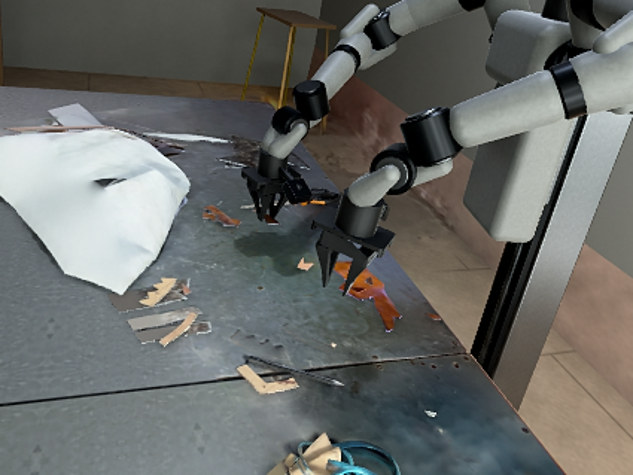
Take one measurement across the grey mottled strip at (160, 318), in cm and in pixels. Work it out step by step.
Real size ≈ 11.0 cm
Edges: (129, 325), (200, 311)
Apparent size = √((200 - 129)² + (325 - 311)²) = 72 px
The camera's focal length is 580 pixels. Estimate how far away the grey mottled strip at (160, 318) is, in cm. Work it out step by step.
Depth = focal length × real size / apparent size = 580 × 11.0 / 72 = 88.6 cm
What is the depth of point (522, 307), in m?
1.235
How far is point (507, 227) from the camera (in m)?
1.101
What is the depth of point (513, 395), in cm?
134.1
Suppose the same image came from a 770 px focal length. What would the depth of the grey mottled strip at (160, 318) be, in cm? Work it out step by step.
Depth = focal length × real size / apparent size = 770 × 11.0 / 72 = 117.6 cm
